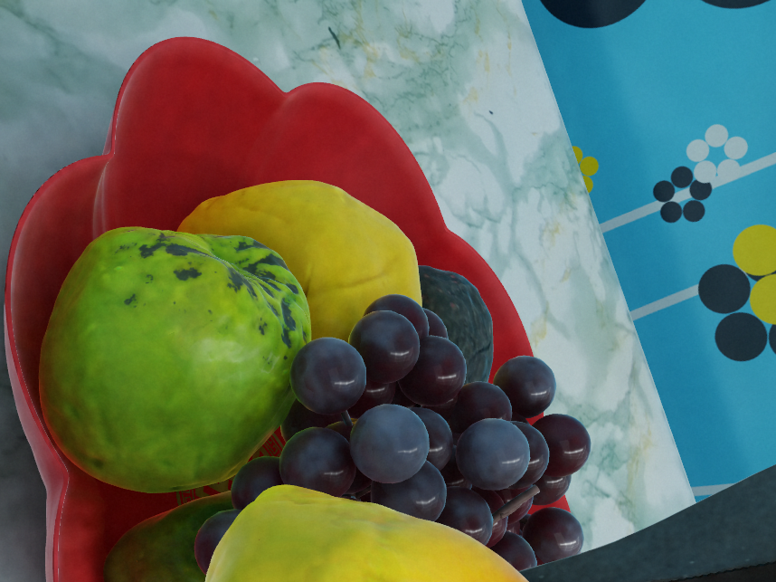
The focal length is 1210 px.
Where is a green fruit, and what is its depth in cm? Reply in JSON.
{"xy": [177, 331], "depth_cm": 26.7}
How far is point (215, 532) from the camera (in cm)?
27.7
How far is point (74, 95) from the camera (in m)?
0.37
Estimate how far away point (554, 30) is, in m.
0.72
